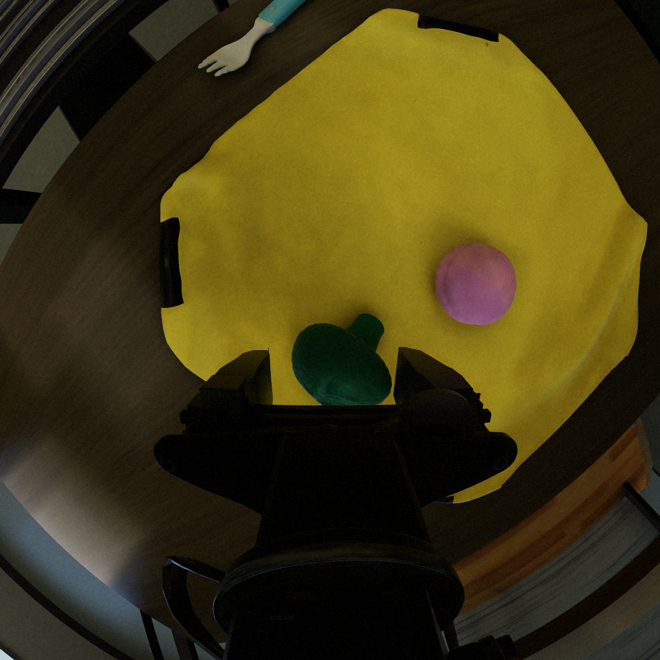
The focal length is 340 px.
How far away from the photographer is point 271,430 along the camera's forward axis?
81 mm

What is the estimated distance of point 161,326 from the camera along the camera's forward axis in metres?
0.184

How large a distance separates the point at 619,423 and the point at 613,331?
9.4cm

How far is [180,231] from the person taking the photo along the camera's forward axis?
159 mm

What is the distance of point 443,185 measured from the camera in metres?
0.165

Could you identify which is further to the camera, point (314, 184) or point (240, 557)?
point (314, 184)

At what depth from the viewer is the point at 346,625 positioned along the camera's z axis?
0.098 ft

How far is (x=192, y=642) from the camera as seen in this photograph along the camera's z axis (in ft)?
0.925

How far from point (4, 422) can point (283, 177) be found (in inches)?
13.18

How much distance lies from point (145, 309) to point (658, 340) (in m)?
0.390

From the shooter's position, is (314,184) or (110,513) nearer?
(314,184)

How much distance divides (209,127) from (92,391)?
0.191 metres

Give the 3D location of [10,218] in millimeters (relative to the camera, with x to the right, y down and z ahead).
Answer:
(-332, -116, 222)

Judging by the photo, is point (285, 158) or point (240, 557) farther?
point (285, 158)

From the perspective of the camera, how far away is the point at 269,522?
0.049 metres

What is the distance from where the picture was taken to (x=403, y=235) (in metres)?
0.171

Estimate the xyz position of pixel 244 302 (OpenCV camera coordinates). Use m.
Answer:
(-0.046, -0.015, 0.178)
